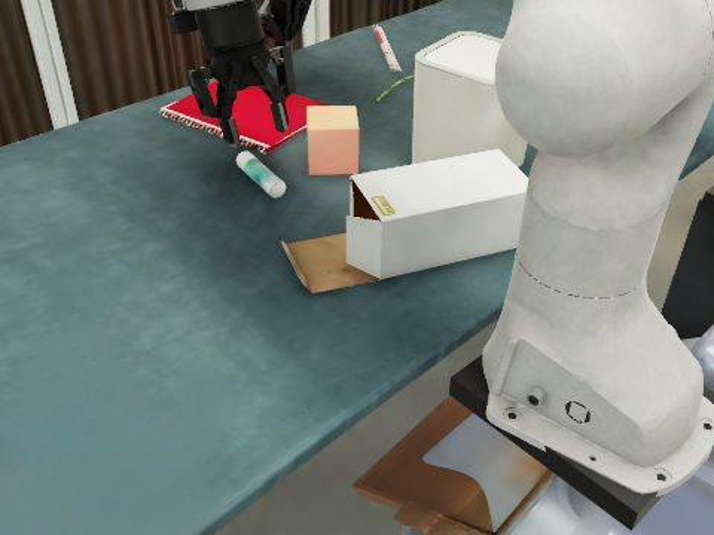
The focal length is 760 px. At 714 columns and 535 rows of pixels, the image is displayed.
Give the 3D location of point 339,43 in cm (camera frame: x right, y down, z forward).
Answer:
(-3.1, -41.8, 141.6)

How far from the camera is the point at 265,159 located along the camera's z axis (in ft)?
3.526

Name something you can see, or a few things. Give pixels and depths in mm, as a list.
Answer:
- white cardboard box (397, 208): 832 mm

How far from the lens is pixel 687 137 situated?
0.551 meters

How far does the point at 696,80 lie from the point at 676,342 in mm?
243

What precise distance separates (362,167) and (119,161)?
336 millimetres

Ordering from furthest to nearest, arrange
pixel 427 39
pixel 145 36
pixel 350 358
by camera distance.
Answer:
pixel 427 39 > pixel 145 36 > pixel 350 358

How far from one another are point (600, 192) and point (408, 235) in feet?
1.017

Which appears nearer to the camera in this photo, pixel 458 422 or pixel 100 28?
pixel 458 422

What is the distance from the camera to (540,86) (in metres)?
0.441

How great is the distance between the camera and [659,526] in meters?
0.904

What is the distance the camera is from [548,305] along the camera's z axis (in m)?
0.617

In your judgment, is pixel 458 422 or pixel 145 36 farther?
pixel 145 36

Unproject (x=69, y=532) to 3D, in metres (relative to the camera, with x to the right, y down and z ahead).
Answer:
(-0.227, 0.210, 0.610)

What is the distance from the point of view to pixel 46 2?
1167 millimetres

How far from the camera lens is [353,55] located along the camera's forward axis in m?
1.373

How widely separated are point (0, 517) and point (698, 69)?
62.0 cm

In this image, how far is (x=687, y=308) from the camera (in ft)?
3.586
